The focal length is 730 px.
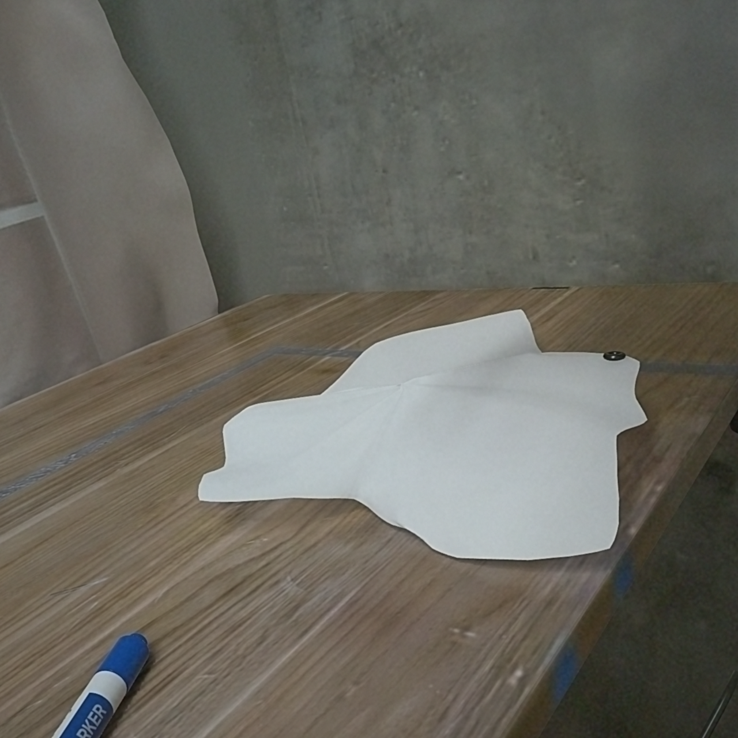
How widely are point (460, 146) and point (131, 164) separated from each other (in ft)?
1.461

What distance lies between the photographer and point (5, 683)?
1.192ft

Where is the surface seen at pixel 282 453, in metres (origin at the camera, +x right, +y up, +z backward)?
(-0.058, -0.057, -0.489)

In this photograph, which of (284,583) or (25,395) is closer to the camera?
(284,583)

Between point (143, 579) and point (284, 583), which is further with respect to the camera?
point (143, 579)

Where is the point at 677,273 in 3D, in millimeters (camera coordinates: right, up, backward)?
(319, 99, -752)

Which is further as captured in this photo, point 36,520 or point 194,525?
point 36,520

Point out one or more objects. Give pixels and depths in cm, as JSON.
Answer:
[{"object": "white cloth", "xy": [450, 444], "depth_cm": 44.0}]

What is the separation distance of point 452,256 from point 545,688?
2.212ft

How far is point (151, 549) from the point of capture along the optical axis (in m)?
0.459

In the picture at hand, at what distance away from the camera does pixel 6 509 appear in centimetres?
56.6

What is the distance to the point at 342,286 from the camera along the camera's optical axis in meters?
1.050

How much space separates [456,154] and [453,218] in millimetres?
77

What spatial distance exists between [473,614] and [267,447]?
211 millimetres

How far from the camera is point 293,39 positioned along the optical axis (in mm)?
940

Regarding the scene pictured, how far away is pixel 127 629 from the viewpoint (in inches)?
15.13

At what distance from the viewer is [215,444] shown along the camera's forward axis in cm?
60.2

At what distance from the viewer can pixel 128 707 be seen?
32.9 centimetres
